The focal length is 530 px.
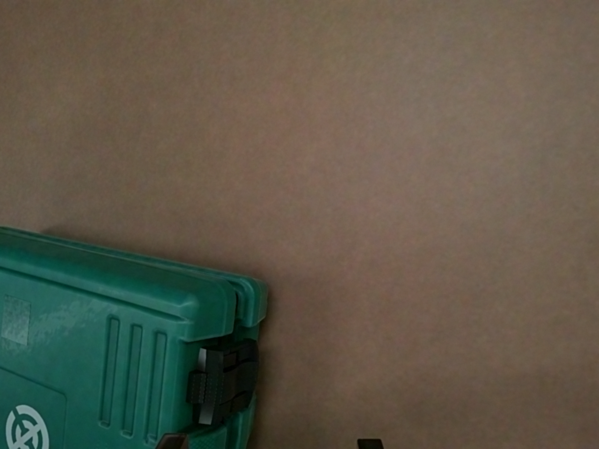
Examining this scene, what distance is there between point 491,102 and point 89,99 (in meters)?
0.311

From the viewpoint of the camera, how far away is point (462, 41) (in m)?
0.320

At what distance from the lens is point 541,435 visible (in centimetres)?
30.4

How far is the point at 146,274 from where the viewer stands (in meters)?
0.309

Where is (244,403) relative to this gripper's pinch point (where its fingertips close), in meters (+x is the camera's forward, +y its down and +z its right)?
(0.172, 0.040, -0.027)

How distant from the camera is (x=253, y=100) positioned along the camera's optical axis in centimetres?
37.4

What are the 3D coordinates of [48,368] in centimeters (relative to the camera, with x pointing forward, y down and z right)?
(32.5, 8.9, -15.5)

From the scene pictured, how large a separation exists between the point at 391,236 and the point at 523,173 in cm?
8.6

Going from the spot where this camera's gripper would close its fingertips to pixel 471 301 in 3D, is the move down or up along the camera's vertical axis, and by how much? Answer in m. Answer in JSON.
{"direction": "up", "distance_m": 0.024}

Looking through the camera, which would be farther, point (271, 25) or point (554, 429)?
point (271, 25)

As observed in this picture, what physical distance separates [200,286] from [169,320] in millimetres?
26

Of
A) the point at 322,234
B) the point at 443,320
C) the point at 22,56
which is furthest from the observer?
the point at 22,56

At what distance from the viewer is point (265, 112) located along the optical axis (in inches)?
14.59

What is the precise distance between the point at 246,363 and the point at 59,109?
0.912ft

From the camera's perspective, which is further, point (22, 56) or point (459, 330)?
point (22, 56)

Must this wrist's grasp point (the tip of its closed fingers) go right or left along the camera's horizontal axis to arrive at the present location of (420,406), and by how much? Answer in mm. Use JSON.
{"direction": "right", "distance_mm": 84}

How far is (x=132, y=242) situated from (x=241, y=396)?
0.535 ft

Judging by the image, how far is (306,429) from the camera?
1.180 ft

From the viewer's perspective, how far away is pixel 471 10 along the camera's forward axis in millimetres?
317

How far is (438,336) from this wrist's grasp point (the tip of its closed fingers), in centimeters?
19.7

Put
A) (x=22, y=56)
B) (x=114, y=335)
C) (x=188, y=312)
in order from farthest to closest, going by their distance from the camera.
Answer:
(x=22, y=56) → (x=114, y=335) → (x=188, y=312)

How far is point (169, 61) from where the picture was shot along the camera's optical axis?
401 mm

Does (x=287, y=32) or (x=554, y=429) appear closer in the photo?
(x=554, y=429)

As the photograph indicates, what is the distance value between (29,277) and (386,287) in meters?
0.228

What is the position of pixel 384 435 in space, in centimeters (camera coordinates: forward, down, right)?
(33.9, 13.6, 5.5)

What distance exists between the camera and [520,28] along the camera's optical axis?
1.008 feet

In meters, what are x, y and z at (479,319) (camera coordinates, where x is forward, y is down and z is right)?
(0.316, 0.057, 0.108)
